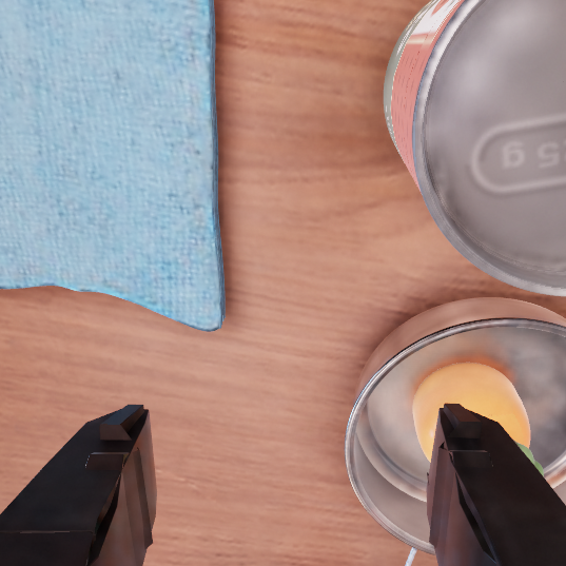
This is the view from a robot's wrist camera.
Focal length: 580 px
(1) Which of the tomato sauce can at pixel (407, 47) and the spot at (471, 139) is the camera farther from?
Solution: tomato sauce can at pixel (407, 47)
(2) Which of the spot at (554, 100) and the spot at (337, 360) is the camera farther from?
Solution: spot at (337, 360)
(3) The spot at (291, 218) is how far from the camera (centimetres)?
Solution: 19.7
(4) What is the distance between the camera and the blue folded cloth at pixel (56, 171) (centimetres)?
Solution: 18.9
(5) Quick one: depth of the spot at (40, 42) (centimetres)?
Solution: 17.3
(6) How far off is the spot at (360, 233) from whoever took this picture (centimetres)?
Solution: 19.6
